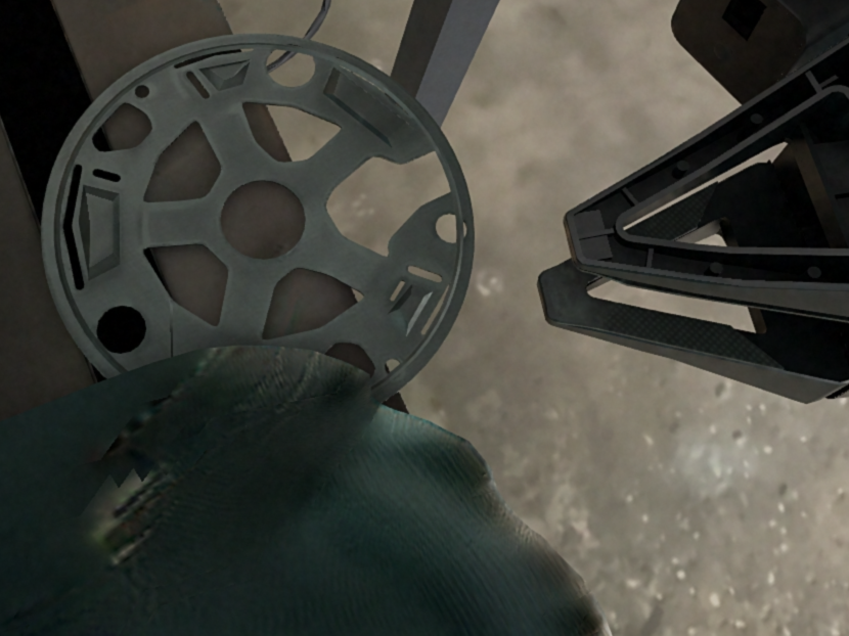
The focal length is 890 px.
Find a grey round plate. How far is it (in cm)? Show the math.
Position in the image: (119, 276)
Endpoints: (45, 193), (474, 231)
Apparent span = √((474 - 45)² + (231 - 193)²) = 431 px
True span ≈ 9.9 cm
Depth = focal length · true span / apparent span = 890 · 9.9 / 431 = 20.4 cm
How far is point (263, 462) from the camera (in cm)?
15.5
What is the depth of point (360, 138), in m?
0.215
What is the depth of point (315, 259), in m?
0.203
